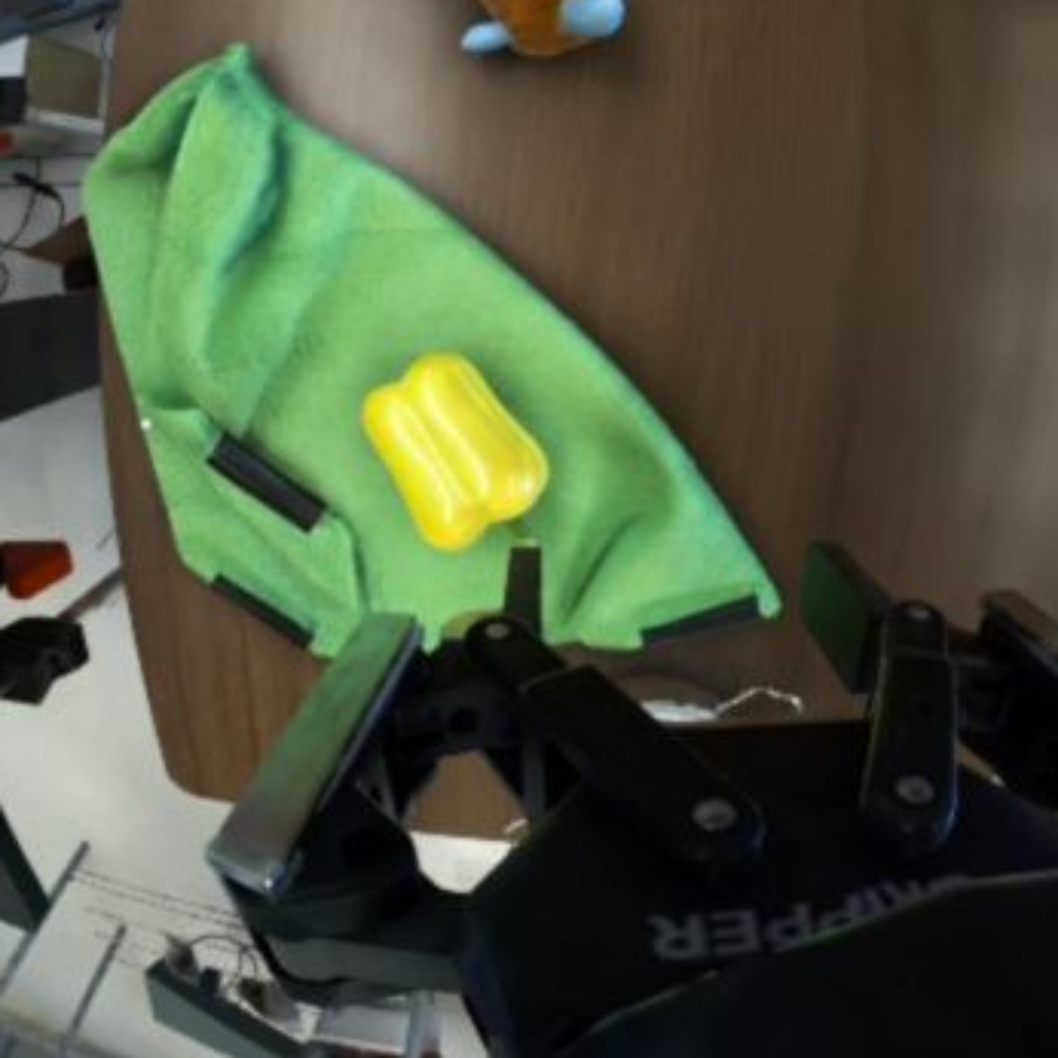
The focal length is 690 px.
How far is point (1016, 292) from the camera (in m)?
0.210
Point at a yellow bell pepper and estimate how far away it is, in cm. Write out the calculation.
Position in the image: (496, 472)
Opposite edges: (414, 364), (496, 522)
Apparent size = sqrt((496 - 414)**2 + (522 - 364)**2) = 178 px
Actual size ~ 5.4 cm
Distance = focal length * actual size / apparent size = 690 * 5.4 / 178 = 20.9 cm
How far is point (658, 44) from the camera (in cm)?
18.3
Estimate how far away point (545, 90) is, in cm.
19.2
